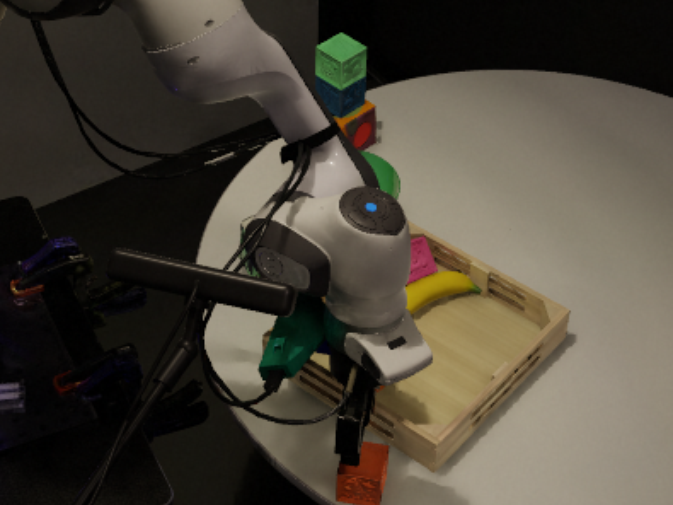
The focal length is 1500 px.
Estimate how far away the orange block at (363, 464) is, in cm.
178.6
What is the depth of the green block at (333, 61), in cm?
220.6
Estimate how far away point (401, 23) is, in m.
3.49
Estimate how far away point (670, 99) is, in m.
2.49
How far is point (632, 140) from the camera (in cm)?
239.8
